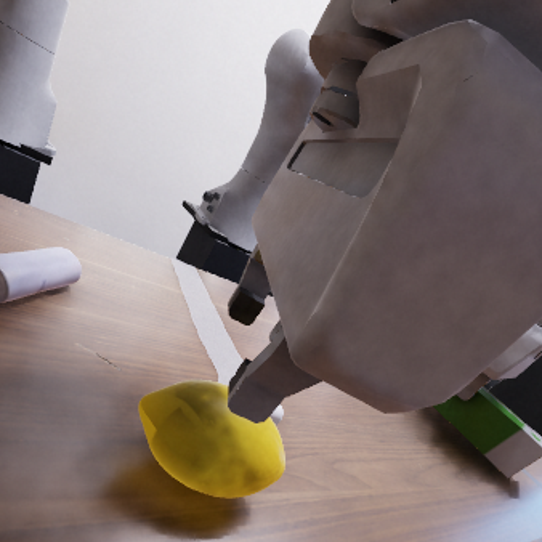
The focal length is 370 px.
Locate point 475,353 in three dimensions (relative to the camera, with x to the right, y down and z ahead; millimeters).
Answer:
(43, 20, 85)

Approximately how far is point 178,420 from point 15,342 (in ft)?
0.42

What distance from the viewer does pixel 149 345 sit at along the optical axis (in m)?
0.30

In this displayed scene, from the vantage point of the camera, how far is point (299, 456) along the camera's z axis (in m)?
0.28

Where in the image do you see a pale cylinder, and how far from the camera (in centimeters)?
(45, 263), 26.8 centimeters

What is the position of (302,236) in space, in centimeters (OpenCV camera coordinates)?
(0.9, -0.8, 13.2)

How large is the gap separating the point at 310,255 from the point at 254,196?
0.77m

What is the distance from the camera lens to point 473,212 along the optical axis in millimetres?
79

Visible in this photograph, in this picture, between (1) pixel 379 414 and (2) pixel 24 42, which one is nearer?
(1) pixel 379 414

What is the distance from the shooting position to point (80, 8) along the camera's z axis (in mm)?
1033

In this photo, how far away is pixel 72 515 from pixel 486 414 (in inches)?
20.74

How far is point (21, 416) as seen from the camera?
0.17m

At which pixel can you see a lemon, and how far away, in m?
[246,462], 0.169 m

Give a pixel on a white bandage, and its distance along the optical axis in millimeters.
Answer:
(222, 363), 343 millimeters

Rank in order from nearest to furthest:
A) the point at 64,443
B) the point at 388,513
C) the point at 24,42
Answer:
1. the point at 64,443
2. the point at 388,513
3. the point at 24,42

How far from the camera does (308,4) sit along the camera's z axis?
1.31 meters

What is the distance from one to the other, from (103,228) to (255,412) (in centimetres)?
126.3

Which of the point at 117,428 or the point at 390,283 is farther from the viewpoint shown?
the point at 117,428

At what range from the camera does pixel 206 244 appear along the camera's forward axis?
0.87 metres

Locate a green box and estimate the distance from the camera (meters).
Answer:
(486, 419), 0.502 meters

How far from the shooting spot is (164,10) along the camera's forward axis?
1.13 m
